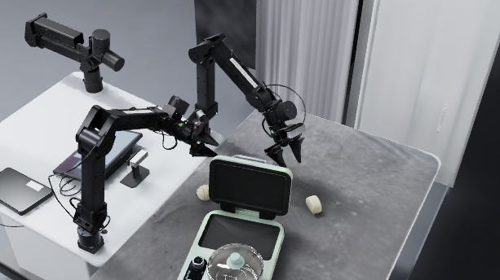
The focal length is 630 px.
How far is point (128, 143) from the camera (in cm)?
219.4
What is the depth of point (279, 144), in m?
2.085
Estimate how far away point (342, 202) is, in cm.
215.8
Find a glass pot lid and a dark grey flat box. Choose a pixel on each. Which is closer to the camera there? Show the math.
Glass pot lid: at (233, 271), depth ≈ 171.5 cm
Dark grey flat box: at (21, 200), depth ≈ 200.5 cm
Compare the depths: 171.5 < 200.5
Answer: glass pot lid
